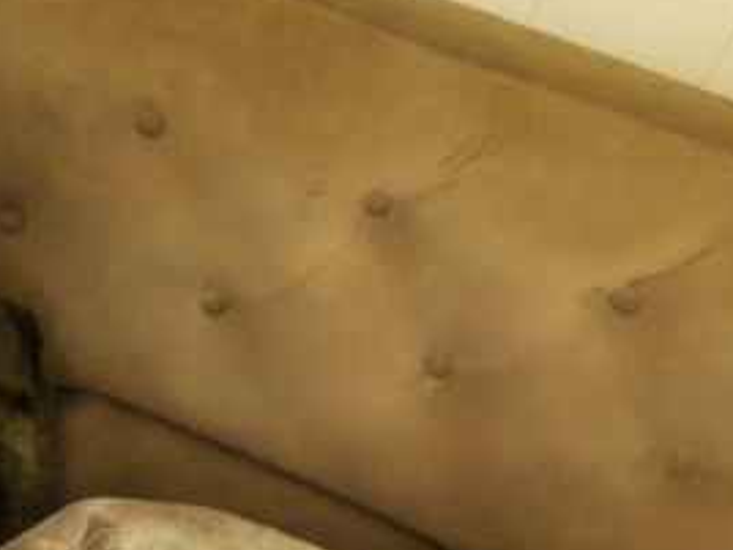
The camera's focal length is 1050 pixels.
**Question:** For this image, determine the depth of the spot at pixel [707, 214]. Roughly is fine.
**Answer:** roughly 65 cm

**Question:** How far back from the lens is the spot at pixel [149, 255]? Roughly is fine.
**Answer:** roughly 69 cm

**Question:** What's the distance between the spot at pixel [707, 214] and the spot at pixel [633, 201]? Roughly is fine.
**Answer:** roughly 5 cm

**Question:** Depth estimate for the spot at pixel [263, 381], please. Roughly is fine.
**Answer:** roughly 72 cm

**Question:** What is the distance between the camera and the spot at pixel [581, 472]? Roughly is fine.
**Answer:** roughly 70 cm

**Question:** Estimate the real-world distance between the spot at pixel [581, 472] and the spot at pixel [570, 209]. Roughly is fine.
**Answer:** roughly 18 cm

